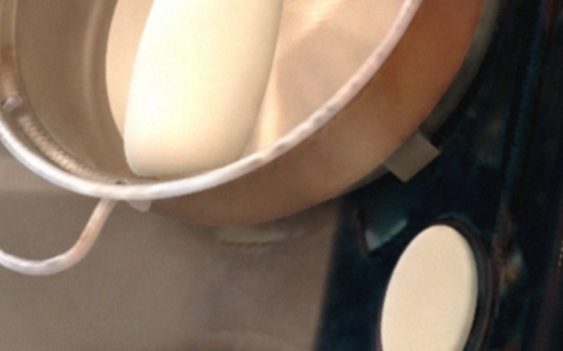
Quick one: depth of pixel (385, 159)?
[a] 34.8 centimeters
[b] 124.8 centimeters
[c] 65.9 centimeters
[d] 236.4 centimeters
a
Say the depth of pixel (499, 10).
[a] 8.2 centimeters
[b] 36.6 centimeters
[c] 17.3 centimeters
b
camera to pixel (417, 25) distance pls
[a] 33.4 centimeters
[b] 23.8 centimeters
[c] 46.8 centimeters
a
